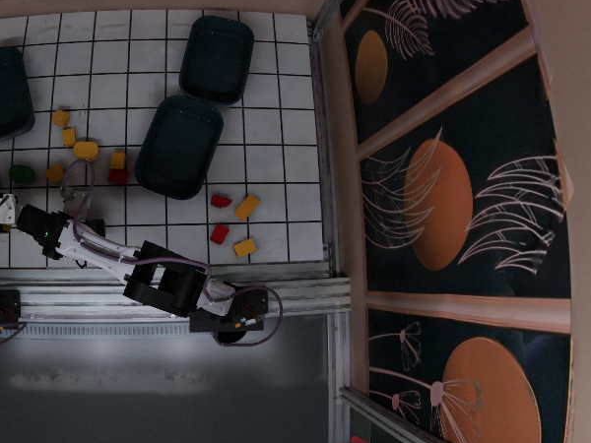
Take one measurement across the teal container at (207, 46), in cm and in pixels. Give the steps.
Real span: about 16.7 cm
Edges: (184, 53), (249, 70)
Span in the image = sqrt((249 - 184)^2 + (70 - 53)^2) = 67 px
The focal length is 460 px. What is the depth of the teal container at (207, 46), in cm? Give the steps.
Distance from the camera = focal length * real span / span in the image = 460 * 16.7 / 67 = 114.7 cm
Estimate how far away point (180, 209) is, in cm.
111.1
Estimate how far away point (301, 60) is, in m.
1.205
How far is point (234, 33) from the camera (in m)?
1.167
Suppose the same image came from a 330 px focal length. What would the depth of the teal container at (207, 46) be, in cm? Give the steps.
Distance from the camera = focal length * real span / span in the image = 330 * 16.7 / 67 = 82.3 cm
